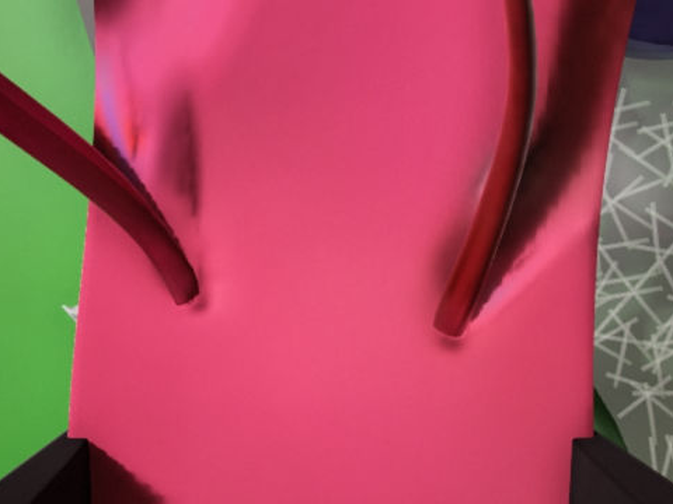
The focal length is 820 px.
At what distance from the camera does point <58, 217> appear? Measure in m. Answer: 0.183m
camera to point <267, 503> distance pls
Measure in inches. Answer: 4.0in
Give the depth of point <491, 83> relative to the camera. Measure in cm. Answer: 9.2cm
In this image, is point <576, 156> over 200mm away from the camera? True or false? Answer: false
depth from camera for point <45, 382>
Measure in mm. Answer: 187mm
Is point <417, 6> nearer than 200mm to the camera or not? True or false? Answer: true
